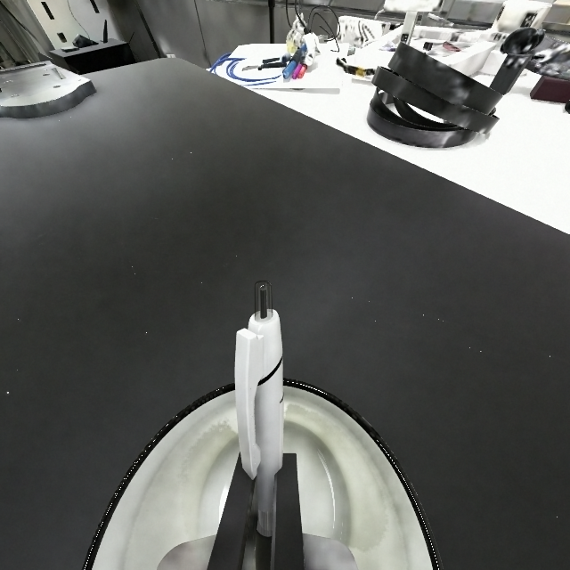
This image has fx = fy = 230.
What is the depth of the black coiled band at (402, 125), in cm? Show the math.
Real size ~ 17.3 cm
Opposite edges: (367, 115), (462, 144)
Size in pixels = sqrt((462 - 367)**2 + (144 - 115)**2) = 99 px
Distance = focal length * real size / size in pixels = 230 * 17.3 / 99 = 40.2 cm
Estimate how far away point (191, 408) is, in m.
0.082
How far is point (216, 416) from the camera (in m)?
0.091
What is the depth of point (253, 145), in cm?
36.1
